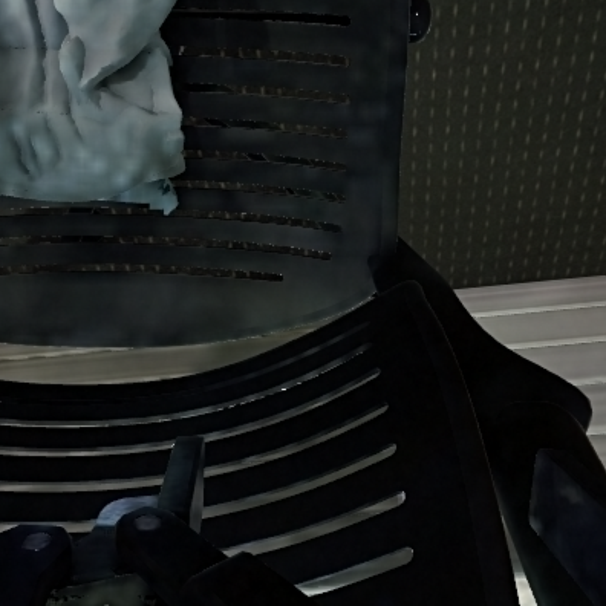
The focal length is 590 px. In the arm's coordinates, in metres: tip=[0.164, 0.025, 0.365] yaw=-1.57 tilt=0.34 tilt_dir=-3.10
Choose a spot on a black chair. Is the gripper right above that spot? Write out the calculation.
Black chair: at (432, 378)
Where the gripper would land: (290, 135)
Gap right in the image ≈ 0.067 m
Gap up in the image ≈ -0.068 m
Image right, in the arm's axes = (cos(yaw), sin(yaw)) = (cos(-1.57), sin(-1.57)) = (0.001, -1.000)
Image up, in the arm's axes = (-sin(yaw), cos(yaw)) = (1.000, 0.001)
Move = gap right × image right + gap up × image up = 0.067 × (0.001, -1.000) + (-0.068) × (1.000, 0.001) = (-0.068, -0.067) m
Target = tip + move = (0.164, 0.025) + (-0.068, -0.067) = (0.096, -0.042) m
Length of the move = √((-0.068)² + (-0.067)²) = 0.095 m
Lined up (within 0.02 m)? 0.095 ≥ 0.02, so no
